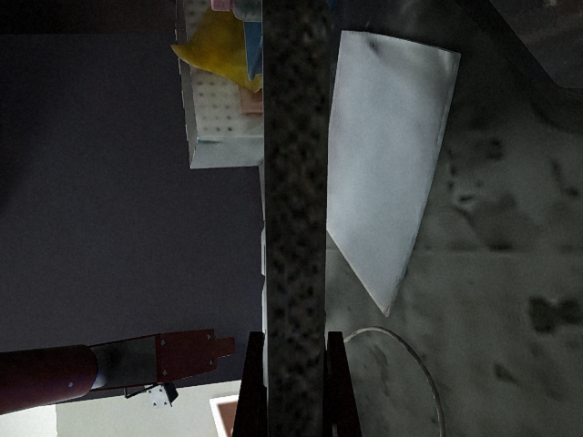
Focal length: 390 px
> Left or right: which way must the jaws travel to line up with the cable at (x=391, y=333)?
right
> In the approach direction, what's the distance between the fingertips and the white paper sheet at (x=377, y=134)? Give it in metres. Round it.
about 0.20 metres
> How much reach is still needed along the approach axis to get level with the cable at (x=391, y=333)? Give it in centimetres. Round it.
about 12 centimetres
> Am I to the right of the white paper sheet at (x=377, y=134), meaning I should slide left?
nope
